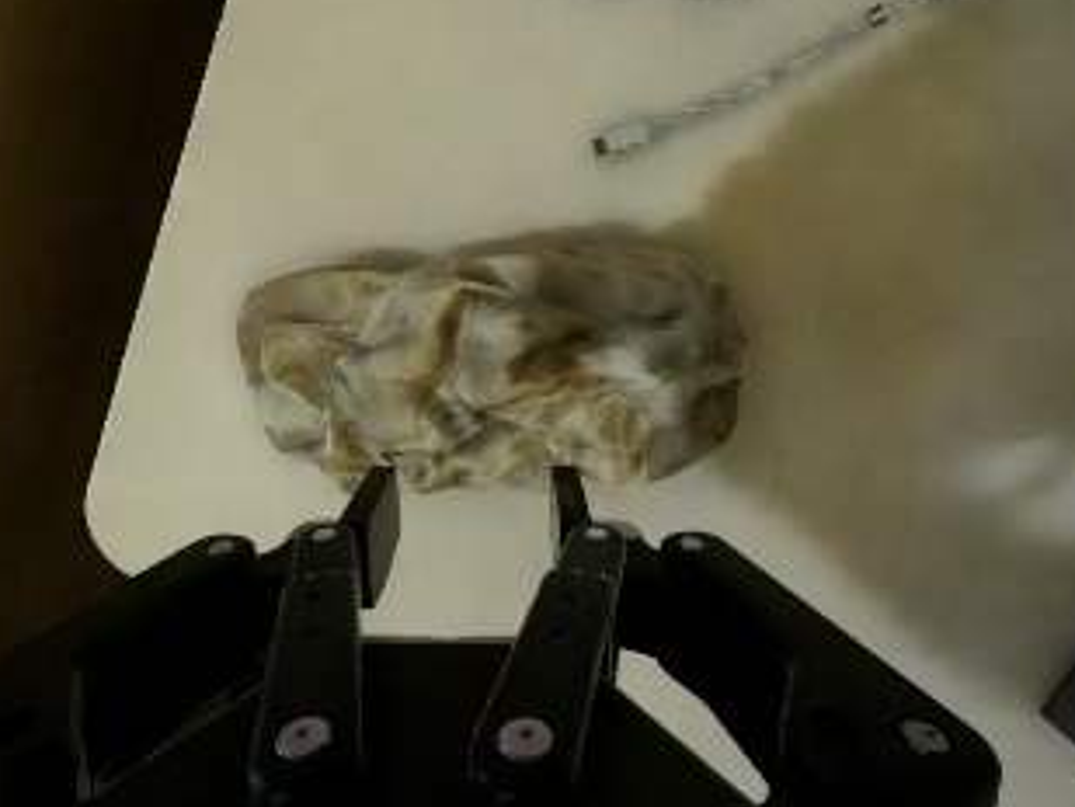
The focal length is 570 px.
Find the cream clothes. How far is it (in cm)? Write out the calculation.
Pixel: (614, 370)
Edge pixels: (251, 392), (740, 356)
Size in the image = sqrt((740 - 251)^2 + (392 - 356)^2) = 490 px
Physical size: about 23.9 cm
Depth = focal length * physical size / size in the image = 570 * 23.9 / 490 = 27.8 cm
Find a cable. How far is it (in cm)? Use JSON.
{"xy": [614, 140], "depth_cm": 27.4}
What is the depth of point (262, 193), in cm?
29.7
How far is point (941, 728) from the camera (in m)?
0.07
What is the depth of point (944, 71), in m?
0.28
